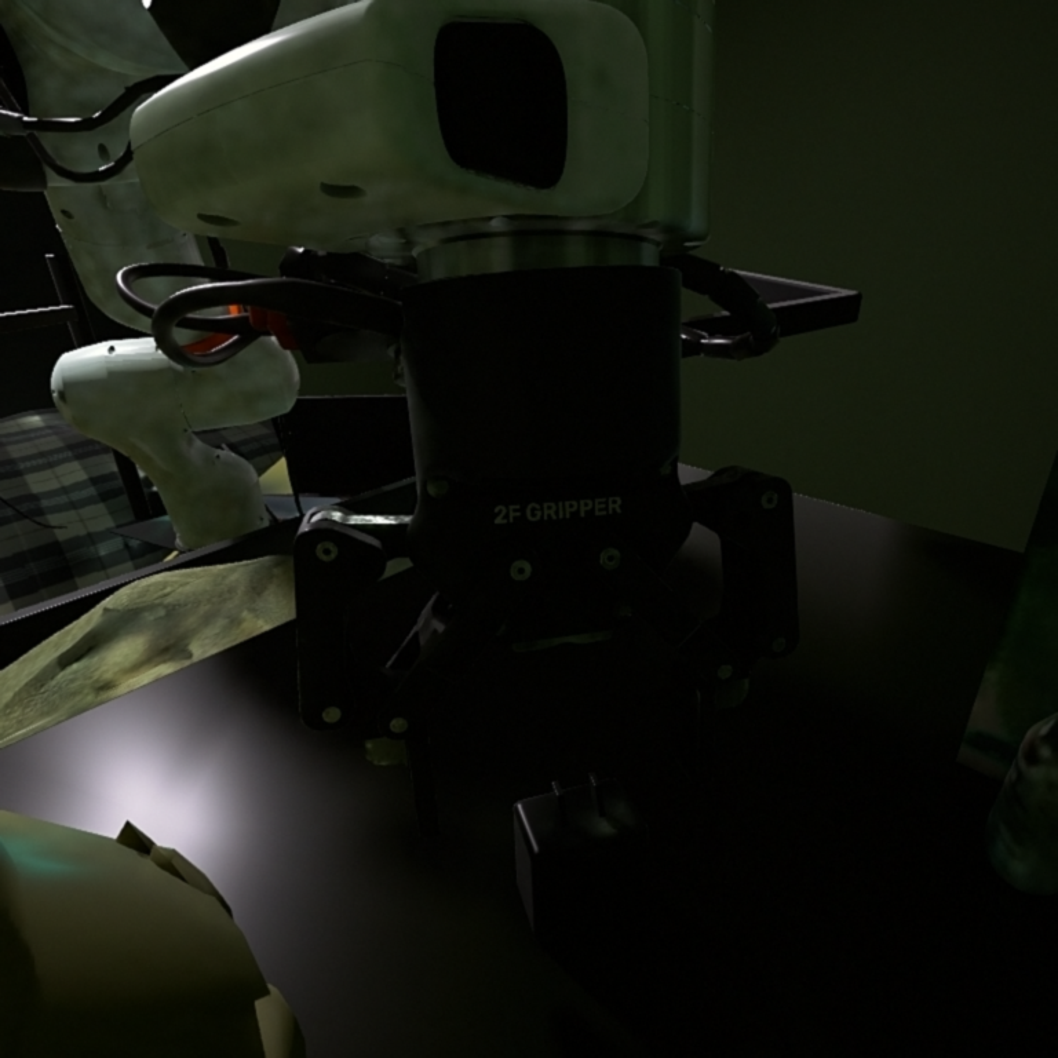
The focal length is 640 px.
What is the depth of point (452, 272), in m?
0.145
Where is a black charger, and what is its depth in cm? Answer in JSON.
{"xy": [569, 856], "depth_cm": 19.9}
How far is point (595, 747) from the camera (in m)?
0.295
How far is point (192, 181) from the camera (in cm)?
10.3
